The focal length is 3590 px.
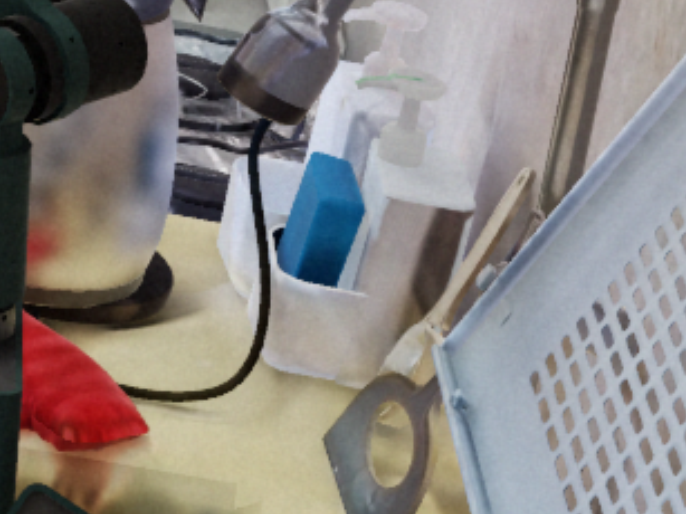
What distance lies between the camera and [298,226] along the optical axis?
215.1 cm

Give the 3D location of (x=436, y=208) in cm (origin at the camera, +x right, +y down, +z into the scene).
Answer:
(5.5, -2.8, 210.0)

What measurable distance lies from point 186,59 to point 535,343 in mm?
1219

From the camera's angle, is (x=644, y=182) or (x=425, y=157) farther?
(x=425, y=157)

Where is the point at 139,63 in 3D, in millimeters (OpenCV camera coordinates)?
(-103, -98, 1828)

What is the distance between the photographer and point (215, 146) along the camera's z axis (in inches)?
98.18

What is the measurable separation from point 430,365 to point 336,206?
112 mm

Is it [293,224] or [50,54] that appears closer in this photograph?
[50,54]

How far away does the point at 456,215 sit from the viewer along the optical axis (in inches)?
82.77

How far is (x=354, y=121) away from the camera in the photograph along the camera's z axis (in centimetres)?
217.7

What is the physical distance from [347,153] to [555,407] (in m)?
0.717

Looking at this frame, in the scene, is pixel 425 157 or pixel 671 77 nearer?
pixel 671 77

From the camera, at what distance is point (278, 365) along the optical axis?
2143 mm

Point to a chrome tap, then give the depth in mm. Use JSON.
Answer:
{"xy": [271, 70], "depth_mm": 1728}

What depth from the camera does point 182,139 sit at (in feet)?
8.161

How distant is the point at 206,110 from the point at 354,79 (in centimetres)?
46.8

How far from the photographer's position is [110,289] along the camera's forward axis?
214.2cm

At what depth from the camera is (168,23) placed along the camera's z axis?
2118 mm
